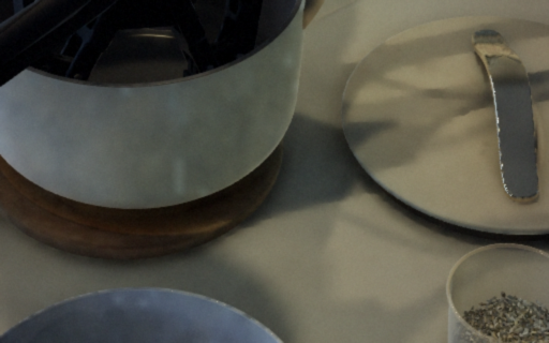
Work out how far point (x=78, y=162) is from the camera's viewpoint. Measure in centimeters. Around 79.7 cm
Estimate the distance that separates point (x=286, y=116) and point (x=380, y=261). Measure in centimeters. Around 10.1 cm
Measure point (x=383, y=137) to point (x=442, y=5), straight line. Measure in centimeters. Around 16.4 cm
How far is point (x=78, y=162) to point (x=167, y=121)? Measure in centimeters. Around 6.0 cm
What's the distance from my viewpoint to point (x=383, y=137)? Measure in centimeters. Around 88.6 cm
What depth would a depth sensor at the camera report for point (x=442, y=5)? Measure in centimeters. Around 101.0 cm
